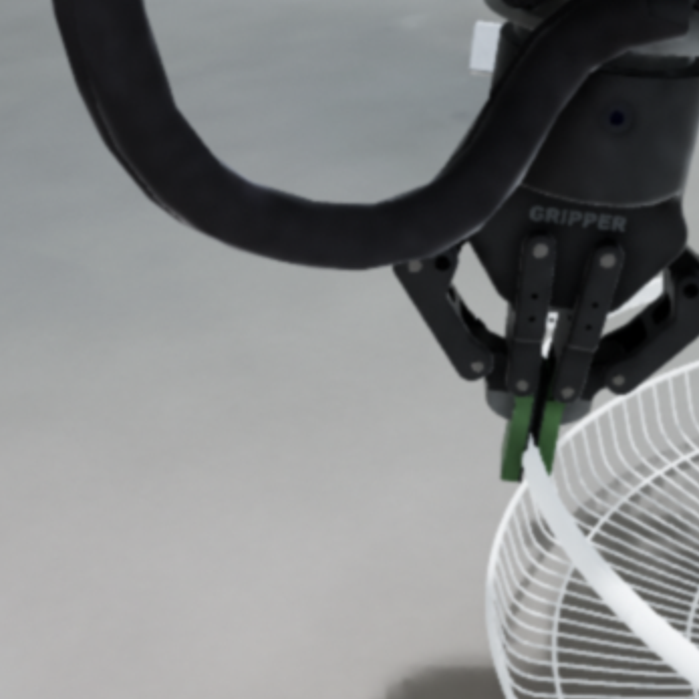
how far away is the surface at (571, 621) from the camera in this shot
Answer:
64.7 centimetres
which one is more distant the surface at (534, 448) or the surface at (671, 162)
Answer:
The surface at (534, 448)
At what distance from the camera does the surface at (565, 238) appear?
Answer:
47.9 centimetres
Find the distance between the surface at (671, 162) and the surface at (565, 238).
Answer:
5.1 centimetres
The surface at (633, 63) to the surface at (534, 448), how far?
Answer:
16.0 centimetres
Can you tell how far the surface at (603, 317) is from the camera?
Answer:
48.5 centimetres
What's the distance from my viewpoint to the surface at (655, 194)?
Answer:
44.9 centimetres
